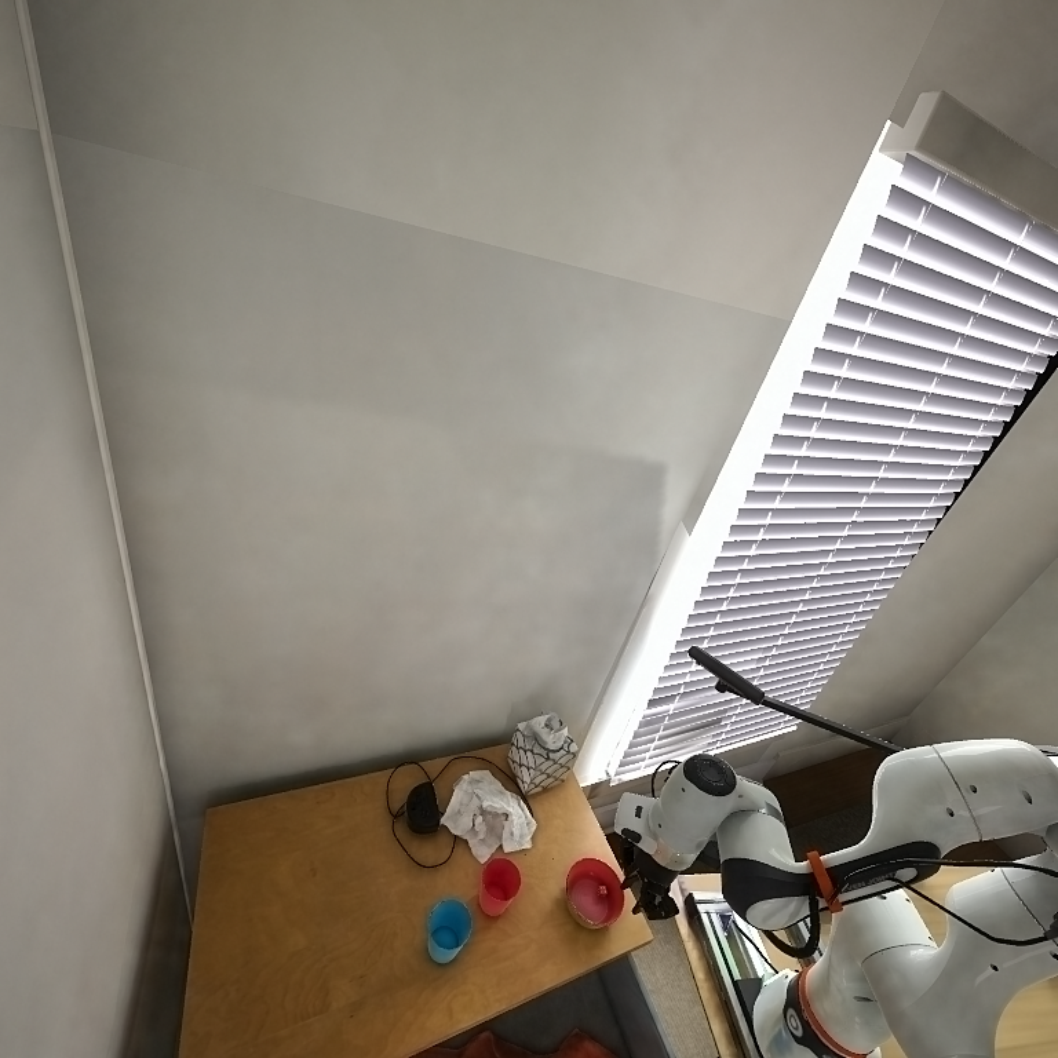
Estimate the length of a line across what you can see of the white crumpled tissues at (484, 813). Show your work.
True size ~ 19.7 cm
Opposite edges: (454, 783), (520, 849)
Size in the image = sqrt((520 - 454)**2 + (849 - 783)**2) = 93 px
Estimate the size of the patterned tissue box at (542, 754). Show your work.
True size ~ 17.8 cm
Opposite edges: (527, 722), (557, 785)
Size in the image = sqrt((557 - 527)**2 + (785 - 722)**2) = 70 px
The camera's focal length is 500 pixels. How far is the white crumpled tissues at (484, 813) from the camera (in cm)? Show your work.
Distance from the camera = focal length * true size / size in the image = 500 * 19.7 / 93 = 105.9 cm
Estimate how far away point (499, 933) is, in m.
0.952
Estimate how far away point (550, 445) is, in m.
0.892
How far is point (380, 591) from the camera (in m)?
0.939
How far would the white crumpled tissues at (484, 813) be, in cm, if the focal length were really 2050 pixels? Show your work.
Distance from the camera = focal length * true size / size in the image = 2050 * 19.7 / 93 = 434.2 cm
